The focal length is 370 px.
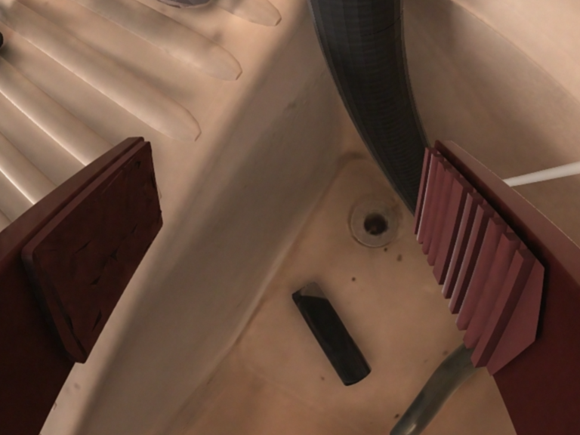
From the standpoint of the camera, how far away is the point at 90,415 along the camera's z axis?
0.128 m

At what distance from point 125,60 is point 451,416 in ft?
1.473

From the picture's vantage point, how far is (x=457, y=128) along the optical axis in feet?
0.699

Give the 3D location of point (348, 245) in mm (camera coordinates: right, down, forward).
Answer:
(62, 30, 384)

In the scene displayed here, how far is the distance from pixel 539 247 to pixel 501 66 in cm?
14.4

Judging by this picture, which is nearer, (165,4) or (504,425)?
(165,4)

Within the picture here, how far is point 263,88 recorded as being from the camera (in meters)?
0.133

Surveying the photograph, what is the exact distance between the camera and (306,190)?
0.972 feet

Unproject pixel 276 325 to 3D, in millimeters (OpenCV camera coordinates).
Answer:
(-14, 117, 386)

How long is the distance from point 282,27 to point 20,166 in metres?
0.116

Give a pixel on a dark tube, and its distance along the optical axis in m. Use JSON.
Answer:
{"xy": [325, 324], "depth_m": 0.361}

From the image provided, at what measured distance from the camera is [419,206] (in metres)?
0.076

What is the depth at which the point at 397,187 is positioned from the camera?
0.223m

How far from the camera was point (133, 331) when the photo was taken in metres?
0.133

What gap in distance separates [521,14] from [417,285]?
0.313 m

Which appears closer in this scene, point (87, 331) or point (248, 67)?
point (87, 331)

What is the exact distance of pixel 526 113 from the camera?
15.8 centimetres

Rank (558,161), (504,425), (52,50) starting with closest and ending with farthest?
(52,50)
(558,161)
(504,425)
